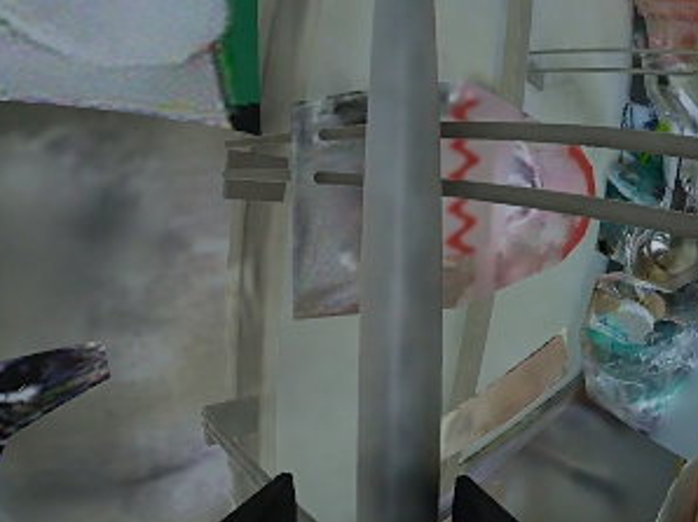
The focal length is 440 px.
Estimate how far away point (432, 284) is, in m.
0.095
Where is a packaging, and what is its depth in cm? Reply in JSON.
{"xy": [645, 375], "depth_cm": 68.6}
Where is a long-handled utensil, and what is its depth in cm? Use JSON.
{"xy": [406, 291], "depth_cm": 9.3}
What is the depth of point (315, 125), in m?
0.138
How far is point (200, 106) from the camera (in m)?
0.124
